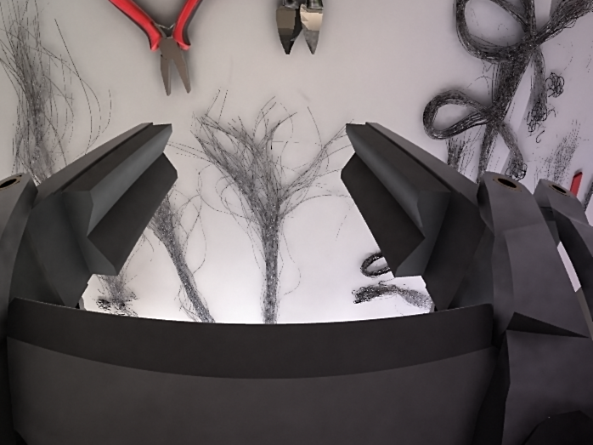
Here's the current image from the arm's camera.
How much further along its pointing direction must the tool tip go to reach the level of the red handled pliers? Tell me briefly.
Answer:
Approximately 8.8 cm.
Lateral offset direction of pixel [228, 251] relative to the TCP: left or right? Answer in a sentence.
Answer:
Pretty sure it's left.
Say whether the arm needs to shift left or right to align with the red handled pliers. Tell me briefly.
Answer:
My answer: left.
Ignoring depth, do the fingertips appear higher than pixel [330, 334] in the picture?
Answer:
Yes.
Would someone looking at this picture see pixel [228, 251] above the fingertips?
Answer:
No.
